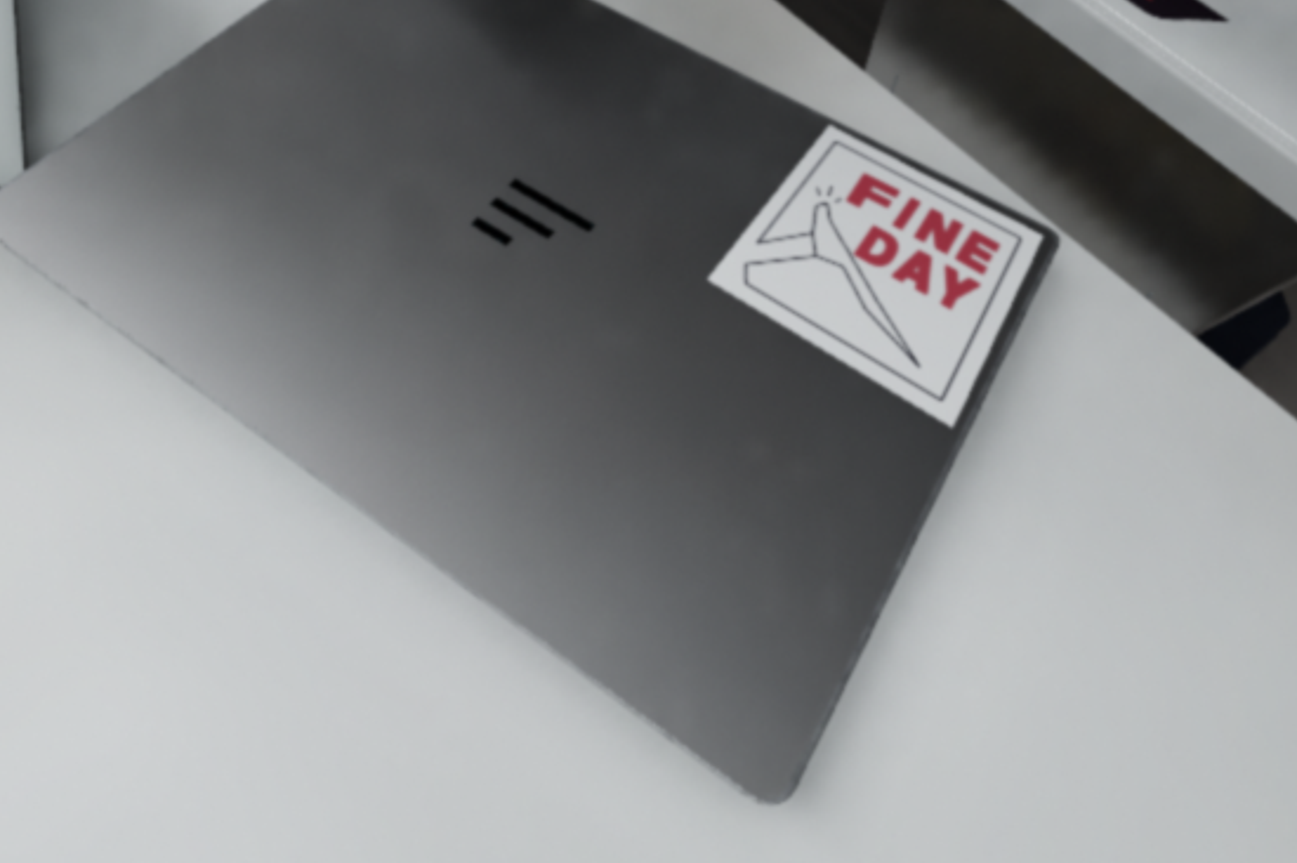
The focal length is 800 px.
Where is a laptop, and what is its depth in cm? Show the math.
Location: (458, 347)
Endpoints: (104, 115), (923, 525)
Size in pixels = √((923 − 104)² + (525 − 115)²) = 916 px
Real size ≈ 32.0 cm
Distance from the camera = focal length × real size / size in pixels = 800 × 32.0 / 916 = 27.9 cm
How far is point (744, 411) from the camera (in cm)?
25.5
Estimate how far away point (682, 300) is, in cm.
27.4
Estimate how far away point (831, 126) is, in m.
0.318
